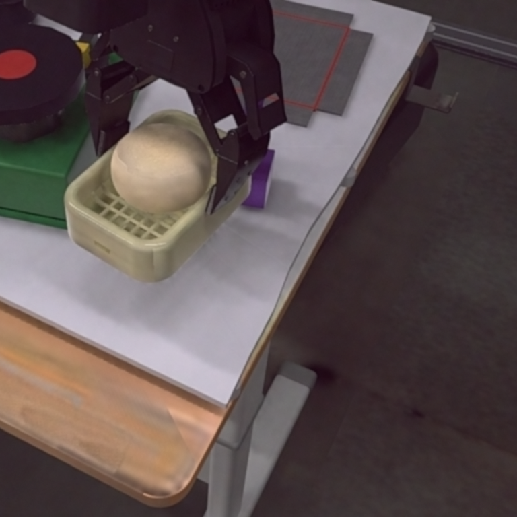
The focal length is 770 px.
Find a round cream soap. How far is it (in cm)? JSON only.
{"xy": [159, 175], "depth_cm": 48.5}
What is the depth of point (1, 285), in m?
0.587
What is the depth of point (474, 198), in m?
1.457
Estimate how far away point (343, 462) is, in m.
1.130
